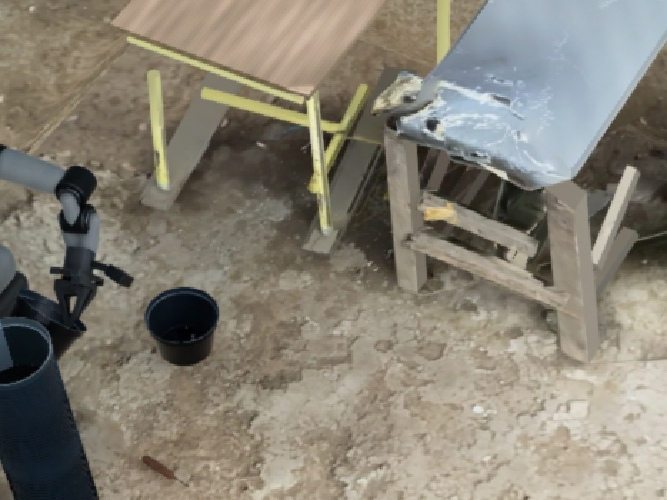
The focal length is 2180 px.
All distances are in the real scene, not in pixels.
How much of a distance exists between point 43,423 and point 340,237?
1.03 m

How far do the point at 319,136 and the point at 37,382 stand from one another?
93.6 cm

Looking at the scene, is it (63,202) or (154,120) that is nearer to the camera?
(63,202)

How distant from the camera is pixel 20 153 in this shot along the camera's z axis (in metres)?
4.04

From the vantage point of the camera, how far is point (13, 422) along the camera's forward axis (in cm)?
365.2

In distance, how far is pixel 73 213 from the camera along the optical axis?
4.02m

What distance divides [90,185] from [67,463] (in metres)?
0.55

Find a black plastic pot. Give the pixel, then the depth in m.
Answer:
(193,313), 4.351 m

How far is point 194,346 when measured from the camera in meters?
4.24

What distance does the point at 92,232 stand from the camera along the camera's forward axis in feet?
13.25

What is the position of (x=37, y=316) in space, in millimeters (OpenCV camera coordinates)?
(-532, 119, 3923)

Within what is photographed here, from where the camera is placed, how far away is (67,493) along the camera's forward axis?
3828 mm

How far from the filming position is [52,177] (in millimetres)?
4018

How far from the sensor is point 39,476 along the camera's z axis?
148.33 inches

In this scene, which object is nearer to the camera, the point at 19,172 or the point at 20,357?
the point at 20,357

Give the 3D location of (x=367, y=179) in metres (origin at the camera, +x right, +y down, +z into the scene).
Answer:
(0.073, -0.150, 4.625)

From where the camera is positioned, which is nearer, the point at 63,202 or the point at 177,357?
the point at 63,202

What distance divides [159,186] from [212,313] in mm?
395
